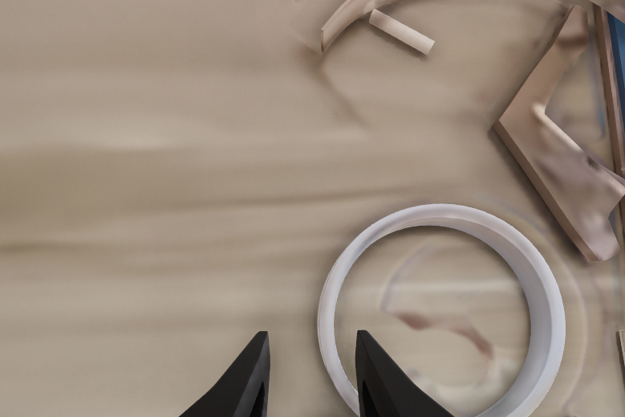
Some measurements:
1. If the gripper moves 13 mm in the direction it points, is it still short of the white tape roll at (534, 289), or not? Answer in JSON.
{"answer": true}
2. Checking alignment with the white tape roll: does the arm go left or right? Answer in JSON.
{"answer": "right"}
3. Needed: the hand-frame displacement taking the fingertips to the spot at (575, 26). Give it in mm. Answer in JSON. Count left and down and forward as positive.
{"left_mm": -105, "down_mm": -94, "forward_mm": 75}
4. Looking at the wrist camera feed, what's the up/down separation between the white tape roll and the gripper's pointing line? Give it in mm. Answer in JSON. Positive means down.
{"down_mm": -4}
